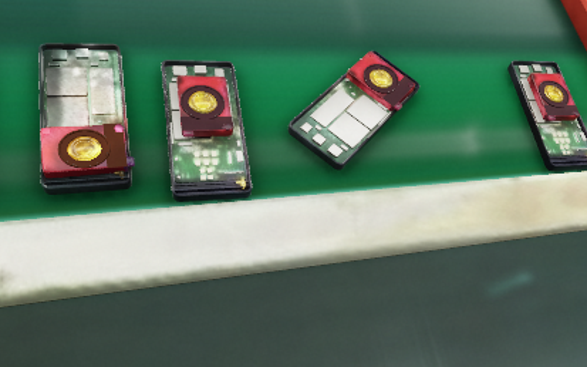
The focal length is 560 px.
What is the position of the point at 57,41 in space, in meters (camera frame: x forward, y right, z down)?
(0.430, -0.157, -0.094)

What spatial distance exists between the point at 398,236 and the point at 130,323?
17.5cm

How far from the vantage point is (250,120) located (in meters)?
0.420

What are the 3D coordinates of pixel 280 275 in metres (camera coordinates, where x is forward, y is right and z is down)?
(0.349, -0.005, 0.059)

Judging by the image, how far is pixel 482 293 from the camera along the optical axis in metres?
0.361

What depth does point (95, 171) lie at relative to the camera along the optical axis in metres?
0.370

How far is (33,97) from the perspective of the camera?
0.403m

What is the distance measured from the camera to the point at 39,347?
12.21 inches

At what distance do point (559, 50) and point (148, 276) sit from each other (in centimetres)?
42.3

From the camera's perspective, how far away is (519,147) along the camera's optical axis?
448mm

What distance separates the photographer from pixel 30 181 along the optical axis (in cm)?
37.1

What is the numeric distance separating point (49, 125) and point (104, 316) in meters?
0.133

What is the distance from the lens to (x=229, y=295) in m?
0.338

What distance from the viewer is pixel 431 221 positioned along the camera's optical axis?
0.385 metres

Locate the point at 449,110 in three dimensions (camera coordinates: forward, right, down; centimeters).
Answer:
(45.7, 13.2, -5.8)
